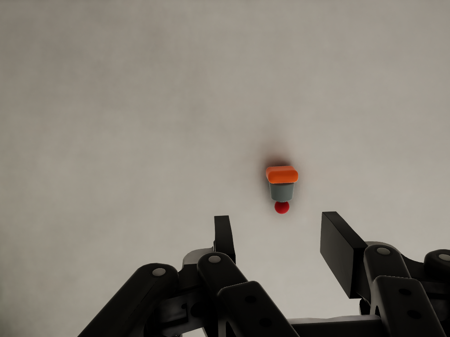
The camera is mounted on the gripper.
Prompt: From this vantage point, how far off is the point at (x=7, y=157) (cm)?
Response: 23.1 centimetres

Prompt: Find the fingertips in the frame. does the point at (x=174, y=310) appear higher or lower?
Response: lower

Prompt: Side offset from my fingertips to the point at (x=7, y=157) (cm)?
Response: 16.1 centimetres left

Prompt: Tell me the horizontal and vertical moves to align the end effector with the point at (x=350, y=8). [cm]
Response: 5.5 centimetres right, 10.9 centimetres up

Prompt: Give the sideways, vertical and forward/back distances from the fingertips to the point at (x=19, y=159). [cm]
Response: 15.4 centimetres left, 1.7 centimetres up, 7.7 centimetres forward

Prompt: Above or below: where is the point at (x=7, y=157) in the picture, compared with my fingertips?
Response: above

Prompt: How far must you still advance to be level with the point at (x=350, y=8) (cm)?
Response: 7.1 centimetres

